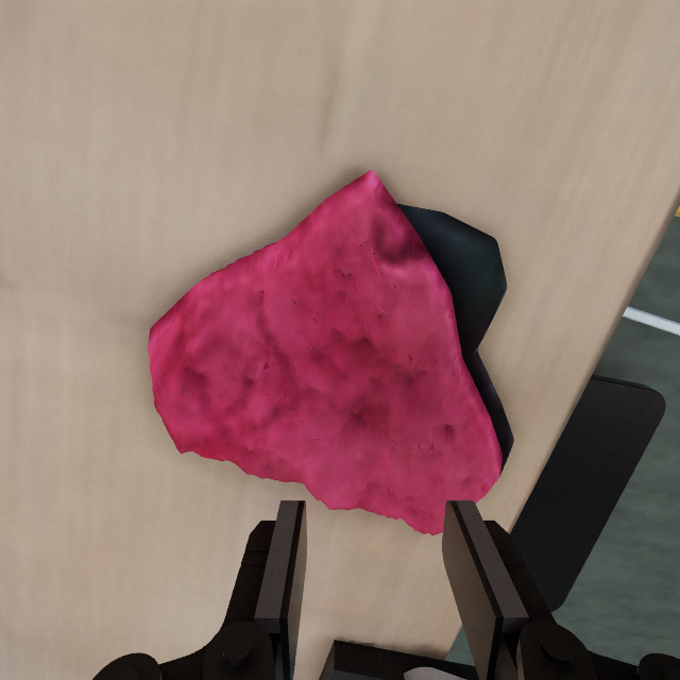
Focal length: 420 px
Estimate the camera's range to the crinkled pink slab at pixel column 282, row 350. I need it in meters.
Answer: It's about 0.178 m away.
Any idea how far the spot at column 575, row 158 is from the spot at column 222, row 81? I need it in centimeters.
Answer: Roughly 15.0 cm in a straight line.
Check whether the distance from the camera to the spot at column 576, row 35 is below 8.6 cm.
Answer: no
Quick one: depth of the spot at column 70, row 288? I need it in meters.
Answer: Somewhere near 0.197 m.
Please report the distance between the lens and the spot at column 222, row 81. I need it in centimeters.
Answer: I'd say 16.8 cm.
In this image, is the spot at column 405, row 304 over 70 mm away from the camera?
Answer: yes
